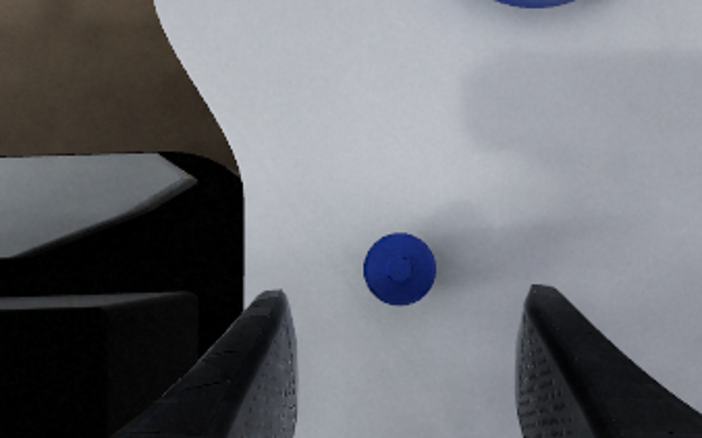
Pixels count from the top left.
Operator: what depth is the blue cylinder seen at <406, 279> at
A: 13 centimeters B: 8 centimeters
Robot: A
Operator: what is the distance from camera to point <640, 262> minus the distance to point <518, 370>
A: 3 centimeters B: 5 centimeters
Robot: B
Operator: In three-dimensional space, how far apart are point <640, 262> and the blue cylinder seen at <406, 279>?
A: 2 centimeters B: 8 centimeters C: 1 centimeter D: 4 centimeters
Robot: B
Operator: Let me check the distance from point <491, 214> to point <657, 237>.
A: 7 centimeters B: 4 centimeters
Robot: B
Operator: What's the depth to point <491, 214>?
A: 67 centimeters B: 18 centimeters C: 27 centimeters D: 43 centimeters
Robot: B
Operator: From where this photo was taken, how far away is point <673, 175>?
A: 17 centimeters B: 84 centimeters C: 29 centimeters D: 50 centimeters
Robot: A
